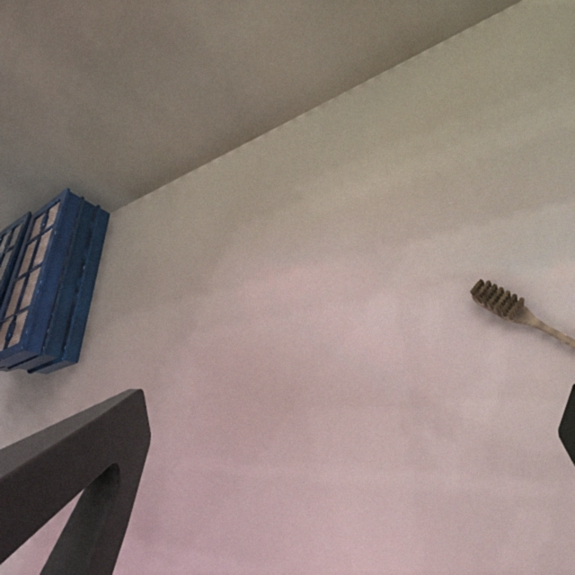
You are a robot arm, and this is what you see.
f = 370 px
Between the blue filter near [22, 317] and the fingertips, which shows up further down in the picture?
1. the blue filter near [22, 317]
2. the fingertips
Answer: 2
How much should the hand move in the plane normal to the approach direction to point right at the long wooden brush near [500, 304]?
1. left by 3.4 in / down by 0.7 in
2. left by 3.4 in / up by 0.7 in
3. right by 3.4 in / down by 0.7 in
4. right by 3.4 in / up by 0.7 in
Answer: 3
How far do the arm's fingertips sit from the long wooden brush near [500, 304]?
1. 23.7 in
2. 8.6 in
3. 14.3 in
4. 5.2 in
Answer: 4
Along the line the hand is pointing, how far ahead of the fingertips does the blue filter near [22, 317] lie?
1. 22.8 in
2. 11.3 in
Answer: 2
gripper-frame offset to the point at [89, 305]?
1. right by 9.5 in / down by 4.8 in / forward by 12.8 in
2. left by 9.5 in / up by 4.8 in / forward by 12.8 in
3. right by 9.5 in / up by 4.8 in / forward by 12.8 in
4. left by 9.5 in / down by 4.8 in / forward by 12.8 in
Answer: 4
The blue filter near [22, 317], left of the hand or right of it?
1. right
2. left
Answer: 2
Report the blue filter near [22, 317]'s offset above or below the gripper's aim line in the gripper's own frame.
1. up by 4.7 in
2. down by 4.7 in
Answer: 2
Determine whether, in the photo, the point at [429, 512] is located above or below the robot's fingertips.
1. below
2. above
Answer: 1
